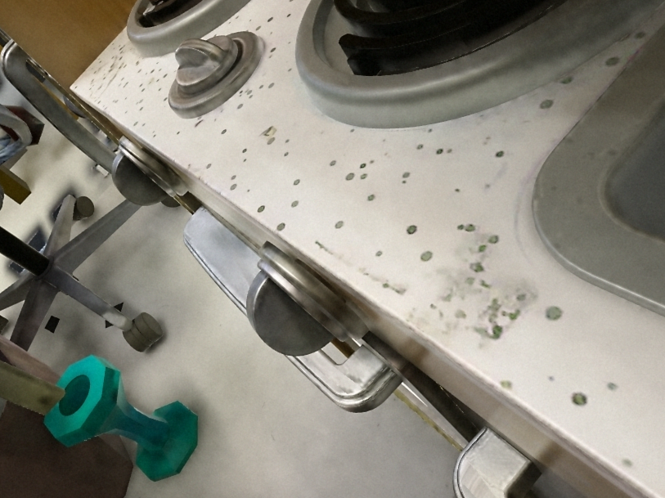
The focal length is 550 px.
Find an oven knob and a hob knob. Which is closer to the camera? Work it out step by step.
Oven knob: pixel (282, 324), depth: about 22.6 cm
Hob knob: pixel (217, 56), depth: about 24.9 cm
Depths: 22.6 < 24.9
Closer to the camera: oven knob
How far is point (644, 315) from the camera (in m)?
0.104
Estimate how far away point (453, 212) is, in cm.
14.3
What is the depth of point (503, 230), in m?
0.131
